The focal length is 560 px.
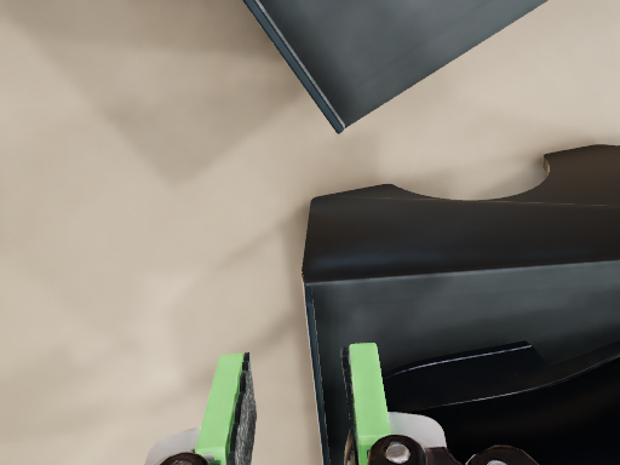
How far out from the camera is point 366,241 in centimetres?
20.7

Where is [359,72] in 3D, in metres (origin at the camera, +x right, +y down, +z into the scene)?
(0.014, -0.045, 0.157)

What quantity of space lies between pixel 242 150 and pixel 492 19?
0.111 metres

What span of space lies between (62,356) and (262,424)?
0.106m

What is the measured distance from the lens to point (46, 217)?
0.716 feet

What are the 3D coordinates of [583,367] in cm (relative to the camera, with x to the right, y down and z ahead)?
(8.3, 4.1, 17.1)

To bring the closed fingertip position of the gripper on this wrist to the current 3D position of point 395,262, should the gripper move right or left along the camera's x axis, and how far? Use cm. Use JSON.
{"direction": "right", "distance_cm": 3.3}

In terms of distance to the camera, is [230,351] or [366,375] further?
[230,351]

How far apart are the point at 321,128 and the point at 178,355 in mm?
124

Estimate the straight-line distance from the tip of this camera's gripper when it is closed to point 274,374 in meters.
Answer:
0.126

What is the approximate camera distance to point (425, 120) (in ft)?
0.791

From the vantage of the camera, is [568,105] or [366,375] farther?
[568,105]

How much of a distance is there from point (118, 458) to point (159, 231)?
0.413ft

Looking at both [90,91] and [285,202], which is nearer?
[90,91]

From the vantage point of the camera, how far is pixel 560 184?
0.234 metres

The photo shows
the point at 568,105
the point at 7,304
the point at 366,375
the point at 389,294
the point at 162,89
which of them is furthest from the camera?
the point at 568,105

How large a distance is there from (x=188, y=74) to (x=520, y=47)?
0.456 ft

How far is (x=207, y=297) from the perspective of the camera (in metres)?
0.252

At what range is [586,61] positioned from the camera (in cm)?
24.9

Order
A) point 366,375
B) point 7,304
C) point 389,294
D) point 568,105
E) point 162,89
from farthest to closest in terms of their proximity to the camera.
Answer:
1. point 568,105
2. point 7,304
3. point 162,89
4. point 389,294
5. point 366,375

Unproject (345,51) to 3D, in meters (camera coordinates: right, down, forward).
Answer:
(0.010, -0.049, 0.153)

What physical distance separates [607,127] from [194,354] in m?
0.223

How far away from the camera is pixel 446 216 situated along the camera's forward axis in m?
0.218

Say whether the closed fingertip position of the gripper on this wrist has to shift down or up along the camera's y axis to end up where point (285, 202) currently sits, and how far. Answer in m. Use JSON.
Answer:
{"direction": "up", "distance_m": 0.054}

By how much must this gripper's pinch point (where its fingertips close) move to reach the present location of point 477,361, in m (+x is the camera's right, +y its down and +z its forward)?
(0.059, 0.002, 0.027)

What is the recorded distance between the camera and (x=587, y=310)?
191 millimetres

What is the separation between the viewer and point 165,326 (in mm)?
253
